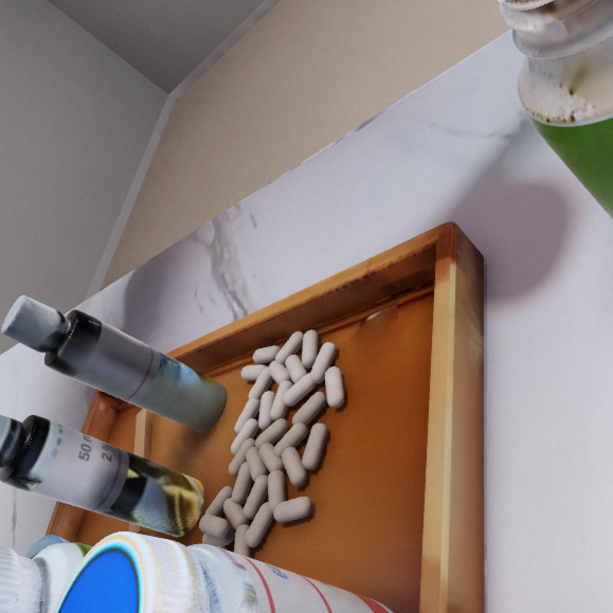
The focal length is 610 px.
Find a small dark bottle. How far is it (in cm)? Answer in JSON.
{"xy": [110, 470], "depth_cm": 25.6}
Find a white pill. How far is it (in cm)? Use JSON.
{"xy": [317, 430], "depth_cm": 23.8}
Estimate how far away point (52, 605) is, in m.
0.169
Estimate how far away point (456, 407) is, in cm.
18.4
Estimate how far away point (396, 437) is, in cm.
21.3
